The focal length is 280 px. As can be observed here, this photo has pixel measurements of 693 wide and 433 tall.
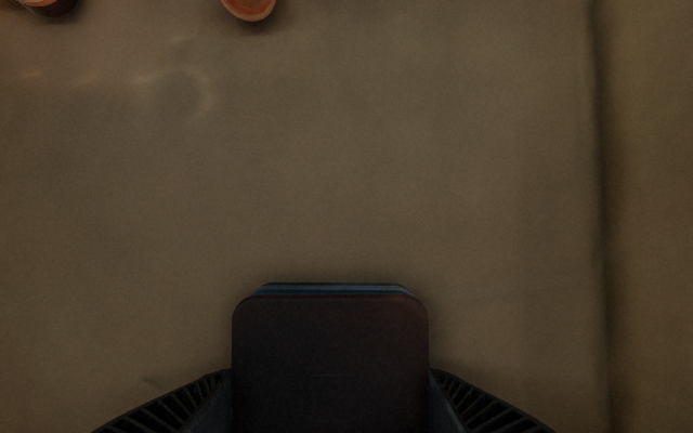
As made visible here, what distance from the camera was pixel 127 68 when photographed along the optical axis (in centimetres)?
13.4

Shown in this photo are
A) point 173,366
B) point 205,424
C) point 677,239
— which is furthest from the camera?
point 173,366

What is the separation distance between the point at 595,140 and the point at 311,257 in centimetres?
14.6

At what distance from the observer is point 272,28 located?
0.134 meters

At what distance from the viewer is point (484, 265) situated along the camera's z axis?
0.128 metres

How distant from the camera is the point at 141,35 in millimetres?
135

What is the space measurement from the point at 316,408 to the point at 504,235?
10.8 cm

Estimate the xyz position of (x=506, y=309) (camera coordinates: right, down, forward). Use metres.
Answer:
(0.073, 0.043, 0.128)

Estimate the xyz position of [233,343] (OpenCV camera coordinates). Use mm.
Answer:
(-42, 47, 103)

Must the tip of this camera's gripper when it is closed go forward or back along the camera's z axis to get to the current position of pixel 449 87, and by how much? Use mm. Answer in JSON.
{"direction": "forward", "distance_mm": 18}

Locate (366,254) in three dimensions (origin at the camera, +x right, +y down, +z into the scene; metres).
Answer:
(0.009, 0.018, 0.129)

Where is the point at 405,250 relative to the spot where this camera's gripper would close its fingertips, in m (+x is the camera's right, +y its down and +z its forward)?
(0.033, -0.055, 0.015)

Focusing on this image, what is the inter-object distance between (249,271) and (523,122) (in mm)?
147

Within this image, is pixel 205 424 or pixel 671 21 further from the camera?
pixel 671 21

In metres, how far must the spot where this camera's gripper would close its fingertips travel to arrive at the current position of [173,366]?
0.075

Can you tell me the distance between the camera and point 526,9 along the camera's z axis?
13.5cm

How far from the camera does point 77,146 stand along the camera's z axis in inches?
5.21

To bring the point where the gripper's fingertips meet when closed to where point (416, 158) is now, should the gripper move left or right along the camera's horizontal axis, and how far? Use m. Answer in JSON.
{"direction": "right", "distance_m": 0.039}

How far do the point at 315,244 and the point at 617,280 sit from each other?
13.7cm

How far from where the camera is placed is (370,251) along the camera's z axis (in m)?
0.129

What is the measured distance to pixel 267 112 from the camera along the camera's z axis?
0.132m

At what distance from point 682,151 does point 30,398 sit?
291 mm

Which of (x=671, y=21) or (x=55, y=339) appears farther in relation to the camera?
(x=55, y=339)

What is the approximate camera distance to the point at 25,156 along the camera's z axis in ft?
0.435

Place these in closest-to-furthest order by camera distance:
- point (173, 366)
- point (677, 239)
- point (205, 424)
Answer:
point (205, 424) < point (677, 239) < point (173, 366)

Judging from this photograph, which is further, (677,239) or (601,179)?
(601,179)

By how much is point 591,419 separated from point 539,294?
60mm
